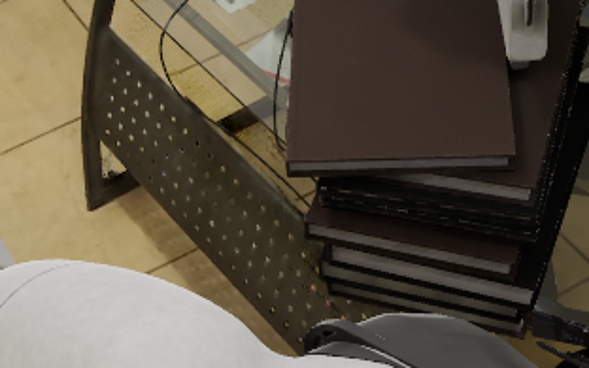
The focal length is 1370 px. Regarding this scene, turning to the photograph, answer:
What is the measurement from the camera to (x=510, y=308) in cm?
141.0

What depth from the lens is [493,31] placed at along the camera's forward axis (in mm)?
1416

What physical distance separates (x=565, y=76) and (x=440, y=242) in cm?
22.5

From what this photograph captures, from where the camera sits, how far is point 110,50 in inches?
94.76

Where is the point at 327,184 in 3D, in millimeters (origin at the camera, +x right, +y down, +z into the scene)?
(32, 0, 1355)

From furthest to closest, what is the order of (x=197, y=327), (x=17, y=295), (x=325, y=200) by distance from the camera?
(x=325, y=200)
(x=17, y=295)
(x=197, y=327)

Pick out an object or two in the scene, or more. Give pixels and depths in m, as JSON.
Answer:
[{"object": "black bound volume", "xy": [495, 227], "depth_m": 1.338}, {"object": "brown bound volume", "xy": [370, 82], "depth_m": 1.377}]

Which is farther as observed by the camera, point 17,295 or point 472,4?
point 472,4

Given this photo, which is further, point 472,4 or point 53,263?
point 472,4

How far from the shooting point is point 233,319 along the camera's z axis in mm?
552

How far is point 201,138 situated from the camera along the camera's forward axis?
7.325 feet

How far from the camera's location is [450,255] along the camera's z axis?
4.492ft

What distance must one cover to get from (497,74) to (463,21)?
0.087 metres

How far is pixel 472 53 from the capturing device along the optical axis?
1.395 meters

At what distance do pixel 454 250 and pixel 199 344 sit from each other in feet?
2.781

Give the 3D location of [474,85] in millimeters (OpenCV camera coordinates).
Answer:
(175, -95, 1362)

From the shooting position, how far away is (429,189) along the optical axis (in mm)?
1336

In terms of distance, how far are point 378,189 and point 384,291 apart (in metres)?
0.152
